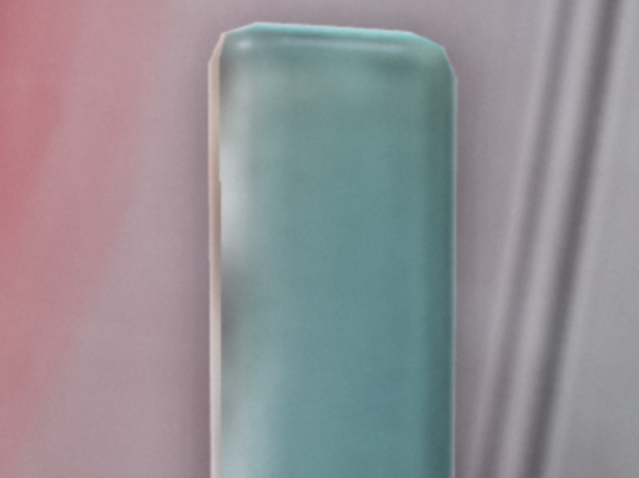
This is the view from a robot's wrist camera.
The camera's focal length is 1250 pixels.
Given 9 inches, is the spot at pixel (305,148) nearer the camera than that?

Yes.

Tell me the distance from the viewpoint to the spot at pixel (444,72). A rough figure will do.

4 inches.

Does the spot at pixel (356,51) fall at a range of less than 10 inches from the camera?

Yes.

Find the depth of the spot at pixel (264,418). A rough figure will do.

4 inches.

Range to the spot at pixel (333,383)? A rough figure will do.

4 inches.

